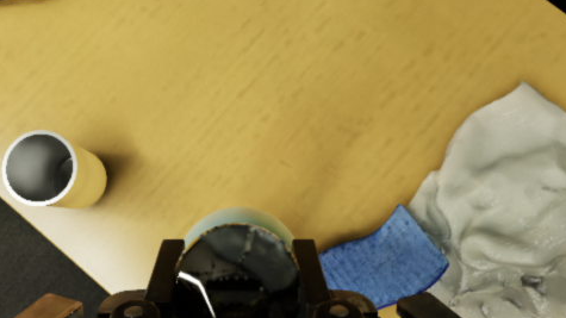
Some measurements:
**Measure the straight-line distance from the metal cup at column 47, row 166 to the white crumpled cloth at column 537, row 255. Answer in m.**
0.403

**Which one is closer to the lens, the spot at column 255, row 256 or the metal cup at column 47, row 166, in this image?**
spot at column 255, row 256

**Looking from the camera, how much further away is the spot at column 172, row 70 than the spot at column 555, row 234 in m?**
0.076

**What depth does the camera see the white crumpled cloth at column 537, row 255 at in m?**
0.399

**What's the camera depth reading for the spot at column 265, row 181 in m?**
0.471

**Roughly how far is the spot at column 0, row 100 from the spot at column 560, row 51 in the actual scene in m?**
0.513

